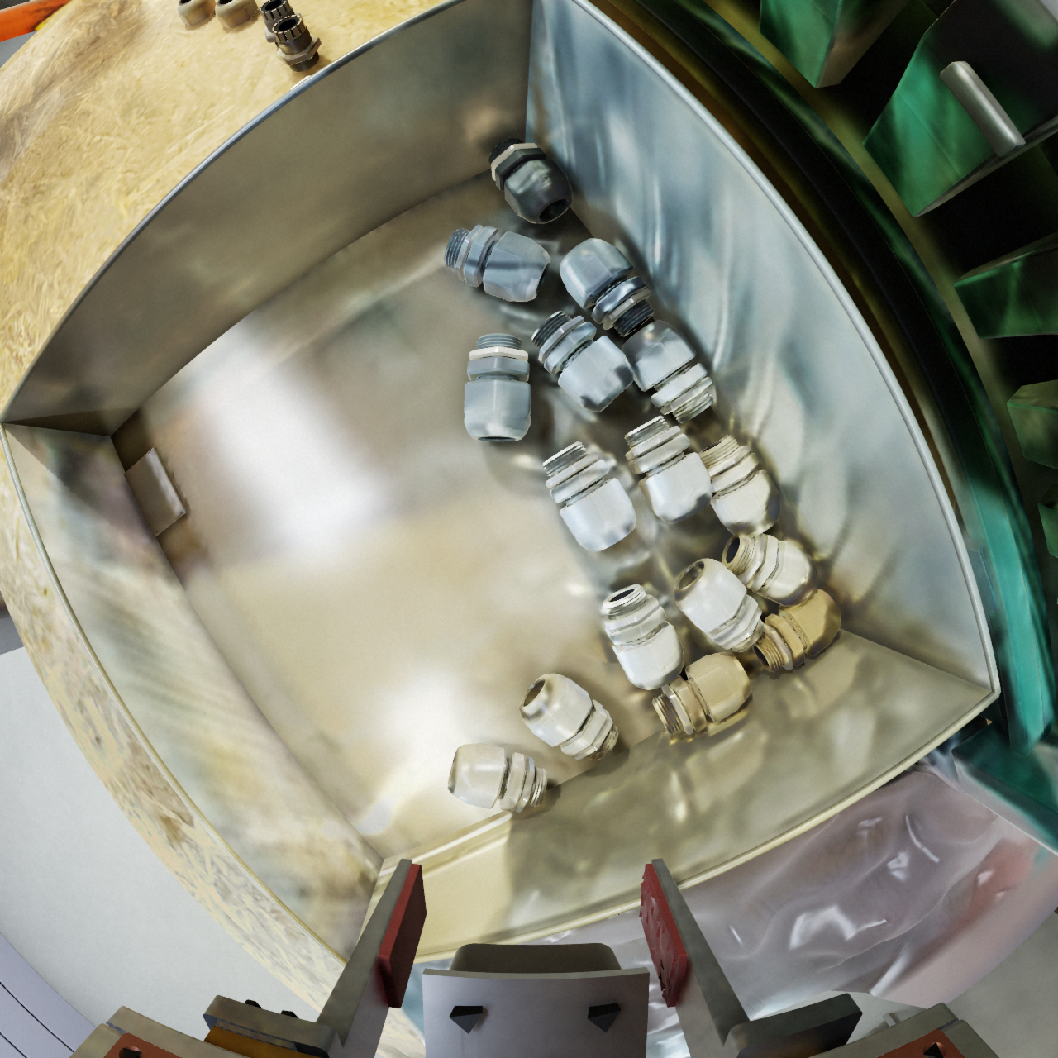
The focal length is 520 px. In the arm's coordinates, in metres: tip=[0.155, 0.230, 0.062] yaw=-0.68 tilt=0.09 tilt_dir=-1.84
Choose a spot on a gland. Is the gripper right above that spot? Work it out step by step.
Gland: pixel (589, 727)
Going straight down, the gripper lands at: (521, 728)
Offset right in the image ≈ 0.030 m
Offset up in the image ≈ 0.012 m
Image right, in the arm's axes = (cos(yaw), sin(yaw)) = (cos(-0.68), sin(-0.68)) = (0.778, -0.629)
Image up, in the arm's axes = (-sin(yaw), cos(yaw)) = (0.629, 0.778)
Move = offset right * image right + offset up * image up = 0.030 * (0.778, -0.629) + 0.012 * (0.629, 0.778) = (0.031, -0.010) m
Goal = tip + move = (0.155, 0.230) + (0.031, -0.010) = (0.186, 0.220) m
Length of the move = sqrt(0.031^2 + (-0.010)^2) = 0.033 m
Lined up (within 0.02 m)? 0.033 >= 0.02, so no
